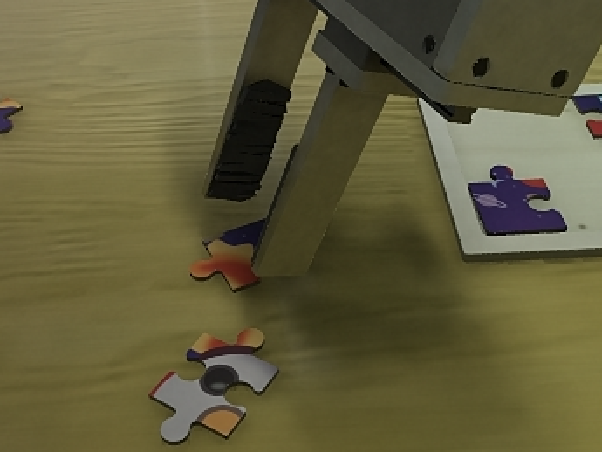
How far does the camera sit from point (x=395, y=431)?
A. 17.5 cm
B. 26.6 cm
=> B
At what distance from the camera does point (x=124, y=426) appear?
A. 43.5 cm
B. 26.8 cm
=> B
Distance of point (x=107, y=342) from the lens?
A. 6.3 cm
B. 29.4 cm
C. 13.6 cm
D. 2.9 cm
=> B
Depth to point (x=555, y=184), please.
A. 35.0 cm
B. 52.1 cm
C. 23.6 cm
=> A
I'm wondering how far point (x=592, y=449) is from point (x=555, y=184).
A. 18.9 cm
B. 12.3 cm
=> B
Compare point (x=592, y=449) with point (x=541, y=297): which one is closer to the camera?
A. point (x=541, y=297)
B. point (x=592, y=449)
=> B
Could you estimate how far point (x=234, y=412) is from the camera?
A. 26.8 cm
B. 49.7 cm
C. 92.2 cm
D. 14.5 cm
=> A
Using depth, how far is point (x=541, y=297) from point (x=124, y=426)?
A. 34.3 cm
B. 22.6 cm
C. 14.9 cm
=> C
